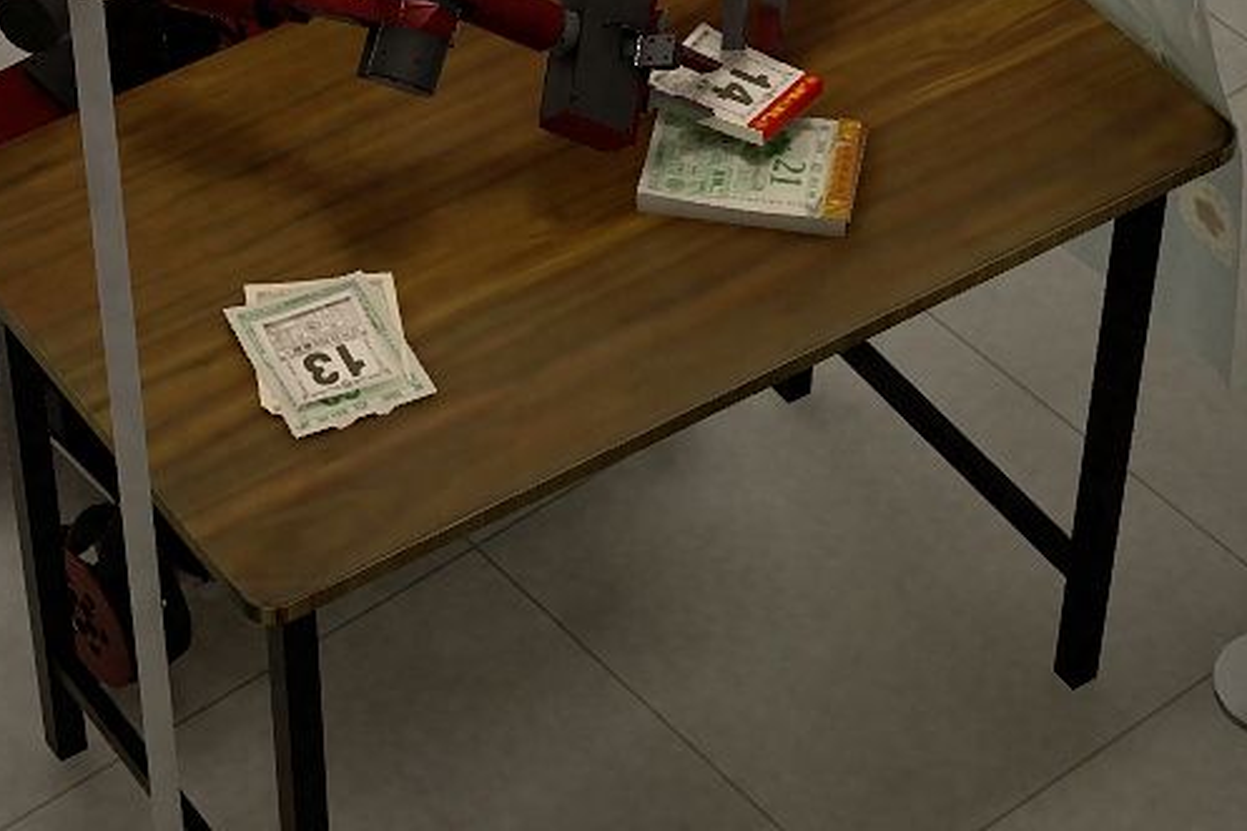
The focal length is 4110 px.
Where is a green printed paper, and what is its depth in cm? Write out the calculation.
Pixel: (252, 312)
Endpoints: (258, 374), (398, 329)
Size in the image = √((398 − 258)² + (374 − 329)²) = 147 px
Physical size ≈ 12.6 cm
Distance = focal length × physical size ÷ size in the image = 4110 × 12.6 ÷ 147 = 352.3 cm
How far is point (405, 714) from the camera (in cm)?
409.4
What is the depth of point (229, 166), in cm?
357.6
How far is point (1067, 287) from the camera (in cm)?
451.3
